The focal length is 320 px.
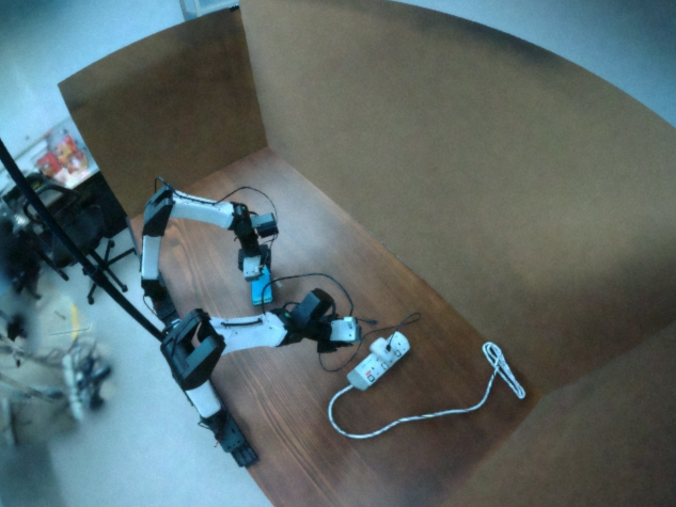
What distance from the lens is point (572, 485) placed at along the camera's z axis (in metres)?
0.299

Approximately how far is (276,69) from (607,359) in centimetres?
140.0

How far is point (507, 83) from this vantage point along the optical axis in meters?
0.465

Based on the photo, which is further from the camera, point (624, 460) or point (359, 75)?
point (359, 75)

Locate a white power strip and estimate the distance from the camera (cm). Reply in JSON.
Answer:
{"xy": [360, 374], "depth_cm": 85.6}

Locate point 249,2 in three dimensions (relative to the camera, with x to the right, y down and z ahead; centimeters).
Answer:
(-34.2, -96.5, 93.7)

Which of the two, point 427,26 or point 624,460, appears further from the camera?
point 427,26

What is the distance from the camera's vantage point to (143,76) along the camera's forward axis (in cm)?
96.0

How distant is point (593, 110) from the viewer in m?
0.360

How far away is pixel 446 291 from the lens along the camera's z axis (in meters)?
0.981

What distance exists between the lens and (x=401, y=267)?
1.093 meters

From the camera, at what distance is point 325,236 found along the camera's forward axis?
118.8 cm

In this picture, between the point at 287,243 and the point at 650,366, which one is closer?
the point at 650,366

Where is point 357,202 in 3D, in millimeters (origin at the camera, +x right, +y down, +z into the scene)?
(70, -186, 1153)

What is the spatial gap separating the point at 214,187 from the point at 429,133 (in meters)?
1.055

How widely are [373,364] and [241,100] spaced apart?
1228mm

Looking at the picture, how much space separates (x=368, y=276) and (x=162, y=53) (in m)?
1.175

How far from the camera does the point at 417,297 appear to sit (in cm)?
102.2

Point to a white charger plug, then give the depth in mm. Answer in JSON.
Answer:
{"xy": [378, 352], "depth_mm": 859}
